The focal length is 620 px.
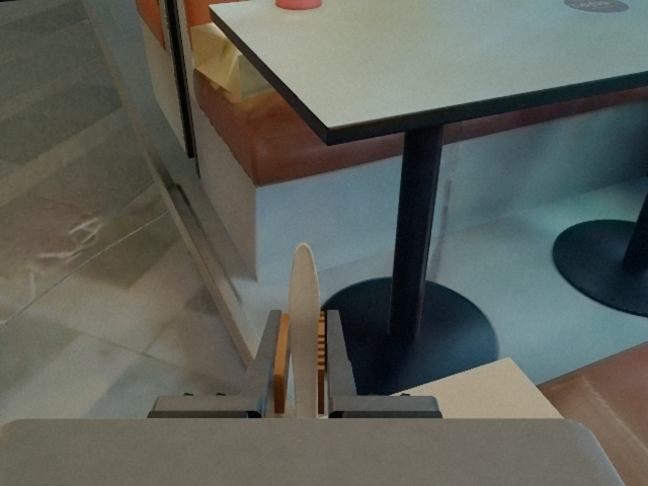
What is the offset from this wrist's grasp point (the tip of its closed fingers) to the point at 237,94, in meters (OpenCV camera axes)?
(-0.196, -0.379, 1.236)

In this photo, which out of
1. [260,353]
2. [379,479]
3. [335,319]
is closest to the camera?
[379,479]

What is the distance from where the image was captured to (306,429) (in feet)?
0.436

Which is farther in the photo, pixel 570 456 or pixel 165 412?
pixel 165 412

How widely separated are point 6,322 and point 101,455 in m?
1.789

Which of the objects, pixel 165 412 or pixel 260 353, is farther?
pixel 260 353

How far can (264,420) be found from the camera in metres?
0.136

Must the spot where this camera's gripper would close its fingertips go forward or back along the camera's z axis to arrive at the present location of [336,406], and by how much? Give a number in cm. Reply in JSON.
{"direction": "back", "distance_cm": 7.1}

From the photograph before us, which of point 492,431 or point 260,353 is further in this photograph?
point 260,353

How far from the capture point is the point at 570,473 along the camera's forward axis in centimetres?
12.1

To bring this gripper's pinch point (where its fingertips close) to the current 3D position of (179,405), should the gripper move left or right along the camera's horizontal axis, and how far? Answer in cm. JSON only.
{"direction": "left", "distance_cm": 2.8}

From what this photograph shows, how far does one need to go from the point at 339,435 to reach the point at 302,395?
98 mm

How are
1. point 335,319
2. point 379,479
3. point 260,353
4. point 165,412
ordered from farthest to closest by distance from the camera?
point 335,319, point 260,353, point 165,412, point 379,479

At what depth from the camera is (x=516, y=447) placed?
0.128 metres

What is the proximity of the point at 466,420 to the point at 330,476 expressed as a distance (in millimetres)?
34

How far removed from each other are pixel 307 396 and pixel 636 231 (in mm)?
1690

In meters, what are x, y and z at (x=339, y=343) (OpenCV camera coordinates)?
(0.005, 0.032, 0.196)

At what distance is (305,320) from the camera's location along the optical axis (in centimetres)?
21.5

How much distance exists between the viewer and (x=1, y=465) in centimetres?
12.3

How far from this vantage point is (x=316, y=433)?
0.432 ft

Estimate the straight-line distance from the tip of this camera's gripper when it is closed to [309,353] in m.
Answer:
0.009

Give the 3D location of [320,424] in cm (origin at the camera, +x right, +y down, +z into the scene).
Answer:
(-0.1, 3.9, 13.5)

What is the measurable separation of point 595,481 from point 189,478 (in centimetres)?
7.8

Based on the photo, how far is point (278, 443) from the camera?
5.07 inches

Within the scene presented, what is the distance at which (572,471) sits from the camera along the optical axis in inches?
4.78

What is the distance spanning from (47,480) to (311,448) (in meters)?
0.051

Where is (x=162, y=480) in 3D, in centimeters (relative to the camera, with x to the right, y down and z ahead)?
(-3.1, 4.6, 11.9)
